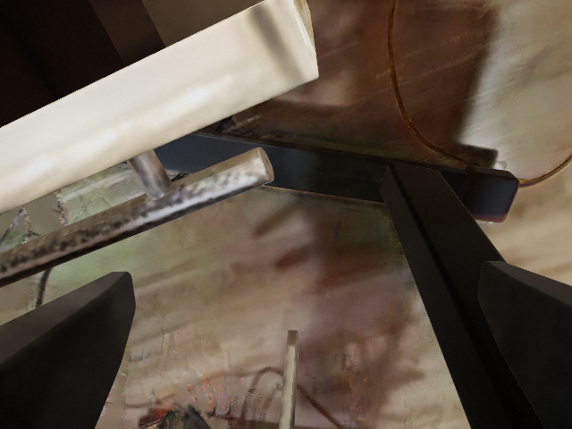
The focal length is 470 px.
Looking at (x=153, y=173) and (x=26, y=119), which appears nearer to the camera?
(x=26, y=119)

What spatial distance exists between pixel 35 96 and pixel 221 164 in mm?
259

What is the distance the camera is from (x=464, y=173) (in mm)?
748

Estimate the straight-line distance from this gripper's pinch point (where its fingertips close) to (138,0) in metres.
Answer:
0.081

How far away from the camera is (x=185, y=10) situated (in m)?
0.148

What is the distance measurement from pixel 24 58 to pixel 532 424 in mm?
426

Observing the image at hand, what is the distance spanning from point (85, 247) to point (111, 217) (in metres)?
0.015

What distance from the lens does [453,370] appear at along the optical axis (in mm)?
385

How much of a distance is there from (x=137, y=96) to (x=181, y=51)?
0.014m

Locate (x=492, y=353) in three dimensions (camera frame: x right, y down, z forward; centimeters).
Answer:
(15.3, 10.3, 34.4)

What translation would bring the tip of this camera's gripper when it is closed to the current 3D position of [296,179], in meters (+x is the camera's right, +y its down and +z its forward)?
(0.012, -0.075, 0.650)

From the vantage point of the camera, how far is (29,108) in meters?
0.328

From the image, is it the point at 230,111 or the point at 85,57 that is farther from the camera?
the point at 85,57

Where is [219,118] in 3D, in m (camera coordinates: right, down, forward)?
(-0.015, -0.021, 0.102)

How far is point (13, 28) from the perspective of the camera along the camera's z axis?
0.341 meters

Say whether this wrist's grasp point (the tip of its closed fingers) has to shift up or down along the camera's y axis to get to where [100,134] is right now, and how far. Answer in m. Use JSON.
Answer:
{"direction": "up", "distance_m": 0.036}

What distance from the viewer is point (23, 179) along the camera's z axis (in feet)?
0.361

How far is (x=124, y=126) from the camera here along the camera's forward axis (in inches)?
4.07

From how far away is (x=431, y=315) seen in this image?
1.485 ft

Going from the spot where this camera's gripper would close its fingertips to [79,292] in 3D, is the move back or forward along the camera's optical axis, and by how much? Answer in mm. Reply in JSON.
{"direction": "back", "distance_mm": 19}

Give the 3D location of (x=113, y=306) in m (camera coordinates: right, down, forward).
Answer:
(-0.036, 0.019, 0.097)

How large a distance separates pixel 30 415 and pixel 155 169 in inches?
3.56

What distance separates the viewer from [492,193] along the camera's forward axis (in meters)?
0.738

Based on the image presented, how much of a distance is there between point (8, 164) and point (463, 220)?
1.762 feet

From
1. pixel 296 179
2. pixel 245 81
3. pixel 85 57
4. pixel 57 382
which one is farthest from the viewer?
pixel 296 179

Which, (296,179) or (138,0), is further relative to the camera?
(296,179)

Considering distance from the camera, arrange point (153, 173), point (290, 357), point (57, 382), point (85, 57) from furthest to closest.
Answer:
1. point (85, 57)
2. point (290, 357)
3. point (153, 173)
4. point (57, 382)
